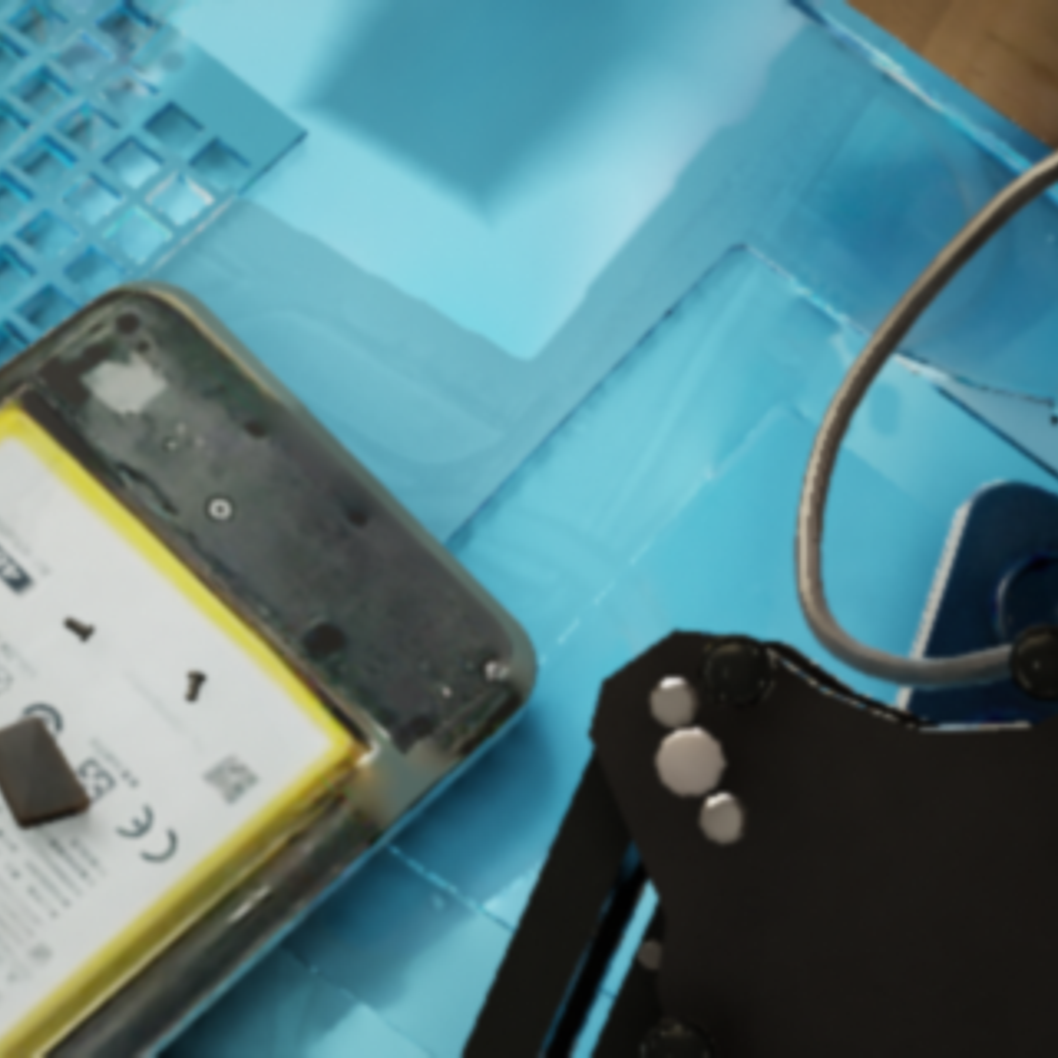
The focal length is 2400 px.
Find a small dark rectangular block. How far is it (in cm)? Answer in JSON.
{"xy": [54, 795], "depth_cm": 27.3}
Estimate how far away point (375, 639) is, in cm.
29.4
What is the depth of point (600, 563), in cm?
31.6
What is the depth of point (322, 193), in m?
0.336
